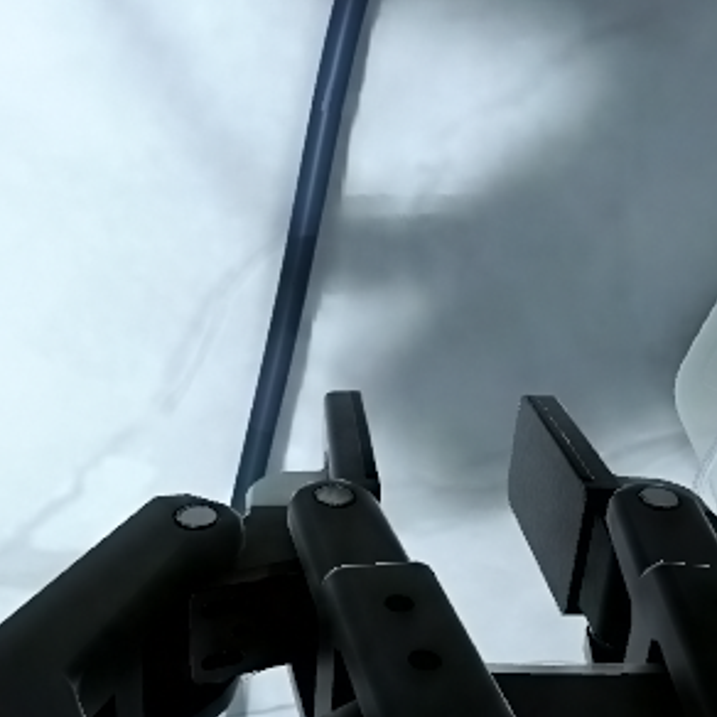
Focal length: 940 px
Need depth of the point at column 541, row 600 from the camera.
39.3 cm
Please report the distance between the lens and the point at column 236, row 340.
31.4 cm
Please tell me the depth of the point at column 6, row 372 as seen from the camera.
30.8 cm
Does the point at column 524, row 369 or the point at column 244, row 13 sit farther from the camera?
the point at column 524, row 369
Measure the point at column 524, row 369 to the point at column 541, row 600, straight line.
11.3 cm
